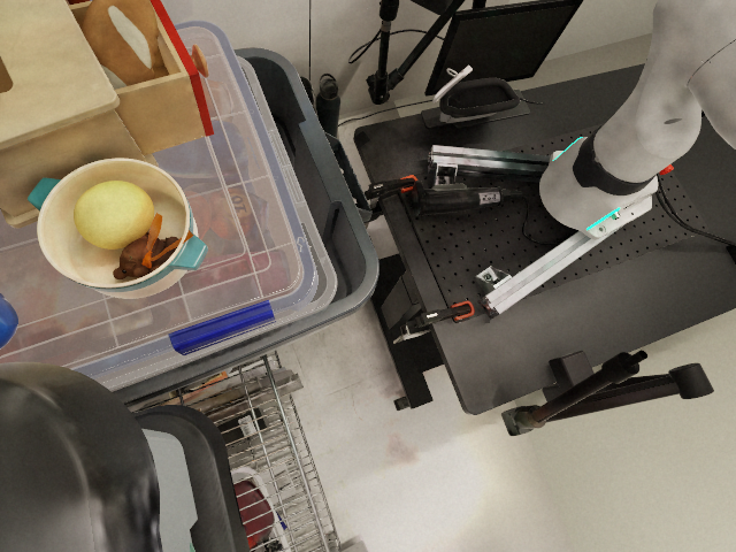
Query: How far does the yellow ball @ x=130, y=220 lie from the point of view of this shot? Round it.
Result: 39 cm.
Query: Along the viewing direction, how far away is the spot at pixel x=625, y=520? Round it.
Result: 140 cm.
Query: How far does the clear storage box @ x=132, y=368 lie from the point of view of this shot? Round it.
Result: 42 cm.
